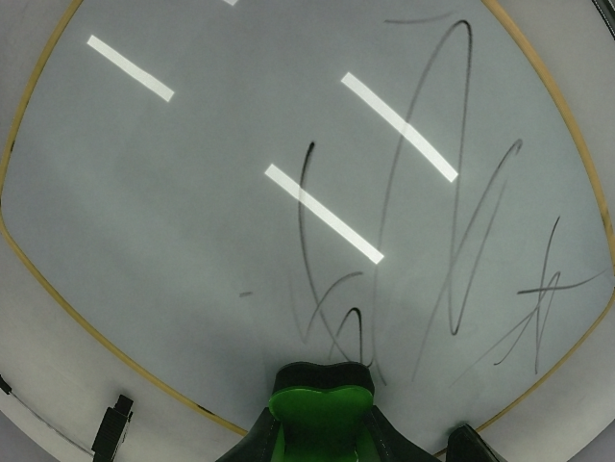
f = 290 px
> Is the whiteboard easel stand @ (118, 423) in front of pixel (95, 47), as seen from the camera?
Nope
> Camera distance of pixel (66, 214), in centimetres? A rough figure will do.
9
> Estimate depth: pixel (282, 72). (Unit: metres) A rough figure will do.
0.07
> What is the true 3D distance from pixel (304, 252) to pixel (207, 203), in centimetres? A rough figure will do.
3
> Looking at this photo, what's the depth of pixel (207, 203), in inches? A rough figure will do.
3
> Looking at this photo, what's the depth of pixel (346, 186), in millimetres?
83
